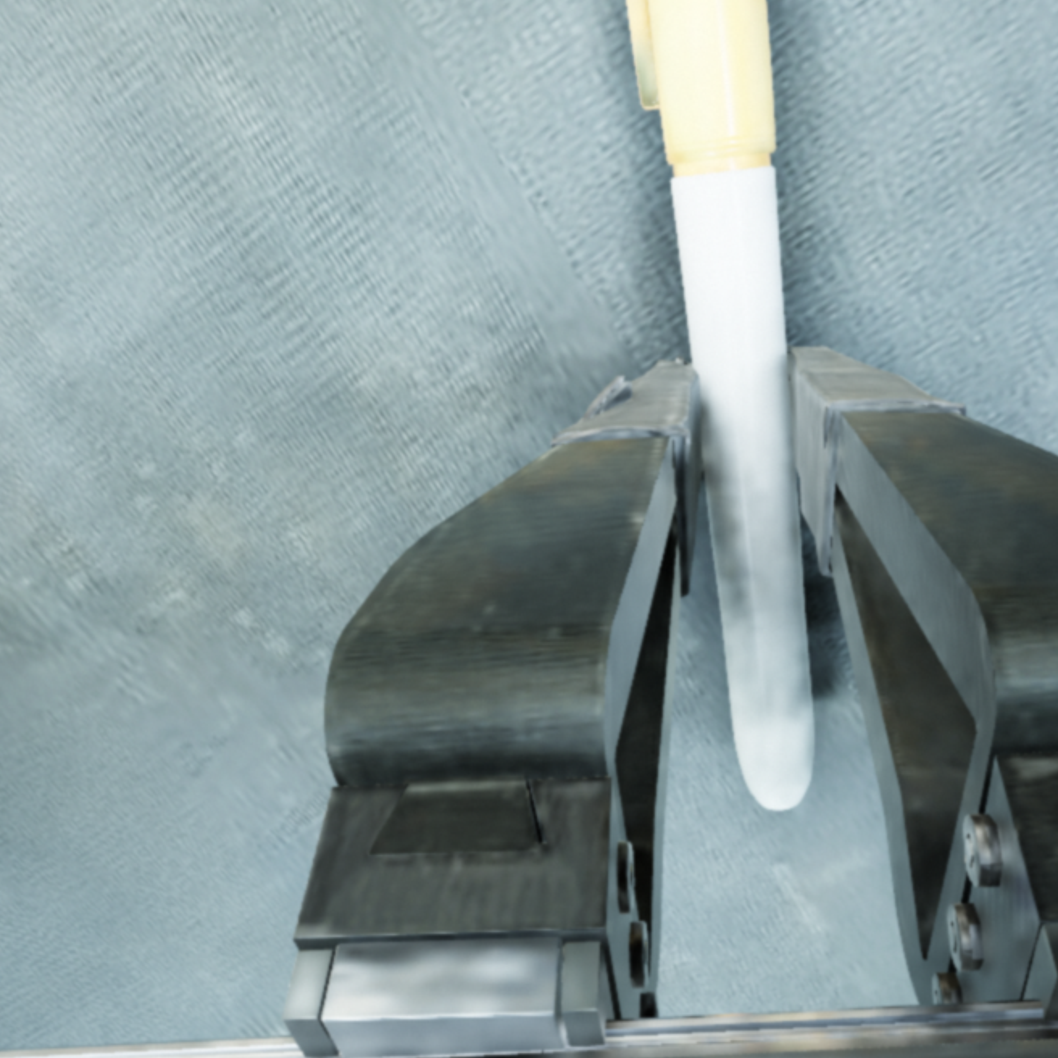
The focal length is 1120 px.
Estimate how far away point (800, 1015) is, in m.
0.069
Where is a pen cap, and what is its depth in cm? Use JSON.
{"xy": [712, 55], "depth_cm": 12.4}
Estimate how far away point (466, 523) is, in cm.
9.7
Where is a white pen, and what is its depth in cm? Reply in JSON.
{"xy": [765, 653], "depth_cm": 14.8}
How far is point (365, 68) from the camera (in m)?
0.145
